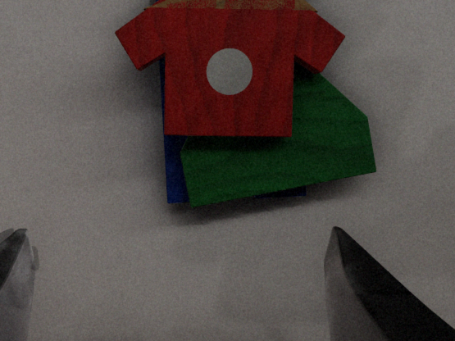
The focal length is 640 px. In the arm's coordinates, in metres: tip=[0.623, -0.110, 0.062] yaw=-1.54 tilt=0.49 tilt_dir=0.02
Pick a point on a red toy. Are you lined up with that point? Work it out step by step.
Red toy: pixel (212, 45)
Spot straight below the gripper: (182, 207)
Offset right in the image ≈ 0.006 m
Offset up in the image ≈ 0.038 m
Image right, in the arm's axes = (cos(yaw), sin(yaw)) = (cos(-1.54), sin(-1.54)) = (0.031, -1.000)
Image up, in the arm's axes = (-sin(yaw), cos(yaw)) = (1.000, 0.031)
Move = offset right × image right + offset up × image up = 0.006 × (0.031, -1.000) + 0.038 × (1.000, 0.031) = (0.038, -0.005) m
New position = tip + move = (0.623, -0.110) + (0.038, -0.005) = (0.661, -0.115) m
Distance to move = √(0.038² + (-0.005)²) = 0.038 m
Lined up (within 0.02 m)? 0.038 ≥ 0.02, so no
